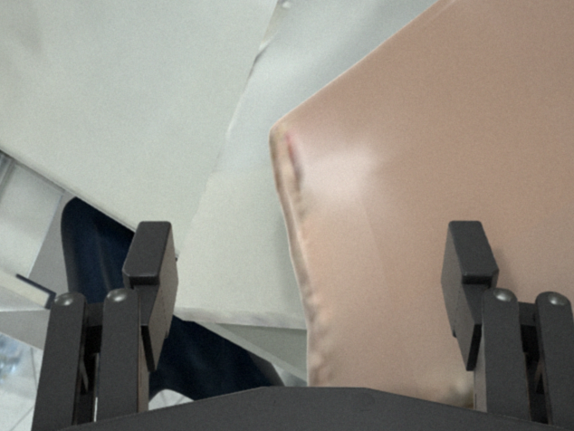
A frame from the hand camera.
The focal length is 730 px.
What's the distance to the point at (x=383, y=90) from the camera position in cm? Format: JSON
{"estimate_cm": 27.1}

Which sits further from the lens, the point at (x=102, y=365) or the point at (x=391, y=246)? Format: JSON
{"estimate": "point at (x=391, y=246)"}

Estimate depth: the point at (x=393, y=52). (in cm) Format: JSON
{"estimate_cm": 28.1}

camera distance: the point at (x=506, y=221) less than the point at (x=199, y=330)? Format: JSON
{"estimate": true}

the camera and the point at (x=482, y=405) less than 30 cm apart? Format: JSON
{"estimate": true}

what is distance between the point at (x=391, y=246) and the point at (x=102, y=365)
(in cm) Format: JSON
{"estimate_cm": 11.5}

